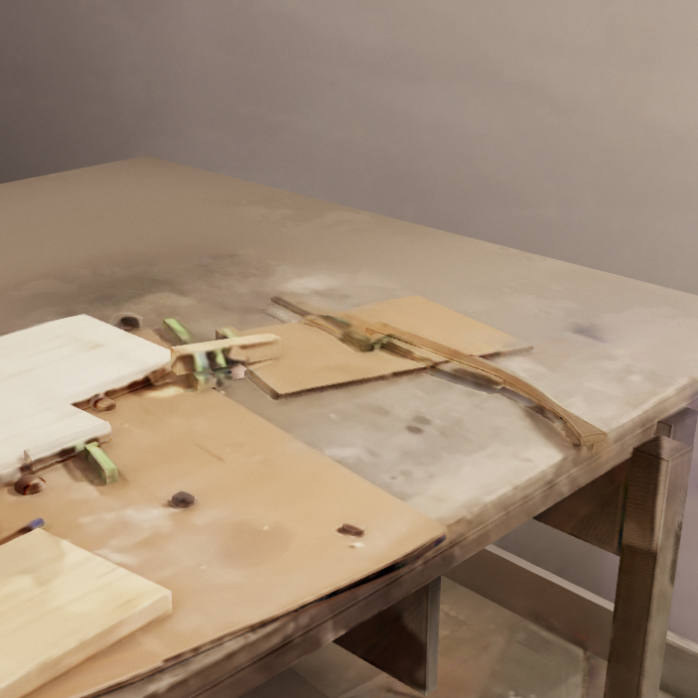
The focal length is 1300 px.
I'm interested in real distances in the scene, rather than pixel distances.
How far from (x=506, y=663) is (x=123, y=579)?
1.332 meters

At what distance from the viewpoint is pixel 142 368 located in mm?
1261

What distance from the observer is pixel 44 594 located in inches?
34.11

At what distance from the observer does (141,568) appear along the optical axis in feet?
3.065

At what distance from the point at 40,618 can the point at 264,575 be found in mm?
165

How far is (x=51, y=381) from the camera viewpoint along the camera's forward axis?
1227mm

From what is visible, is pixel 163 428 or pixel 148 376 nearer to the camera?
pixel 163 428

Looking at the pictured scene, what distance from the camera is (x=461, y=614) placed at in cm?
223.8

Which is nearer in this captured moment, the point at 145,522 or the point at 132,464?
the point at 145,522

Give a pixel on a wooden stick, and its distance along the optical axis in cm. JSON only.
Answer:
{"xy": [190, 361], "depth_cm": 124.0}

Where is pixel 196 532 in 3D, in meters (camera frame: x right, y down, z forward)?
(-0.116, 0.139, 0.984)

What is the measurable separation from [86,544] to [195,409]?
257 mm

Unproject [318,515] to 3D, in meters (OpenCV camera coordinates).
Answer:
(-0.024, 0.130, 1.013)

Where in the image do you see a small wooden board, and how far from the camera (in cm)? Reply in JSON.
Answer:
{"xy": [40, 627], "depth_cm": 83.0}

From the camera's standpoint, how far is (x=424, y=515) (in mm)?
1016

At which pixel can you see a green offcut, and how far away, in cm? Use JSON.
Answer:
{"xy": [180, 329], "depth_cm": 137.6}

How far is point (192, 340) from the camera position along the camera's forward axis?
1.358m

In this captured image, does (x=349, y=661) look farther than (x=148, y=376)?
Yes

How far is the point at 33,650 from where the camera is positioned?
0.805 meters

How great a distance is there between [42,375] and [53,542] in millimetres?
339
